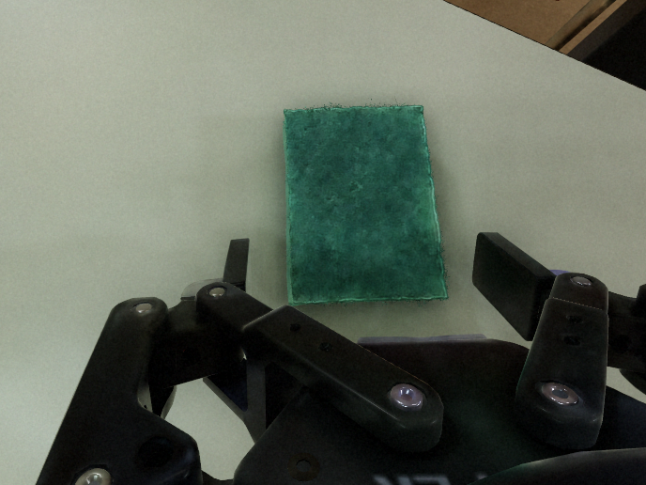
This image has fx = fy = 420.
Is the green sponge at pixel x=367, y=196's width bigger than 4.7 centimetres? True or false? true
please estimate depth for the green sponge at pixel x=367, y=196 around 0.168 metres
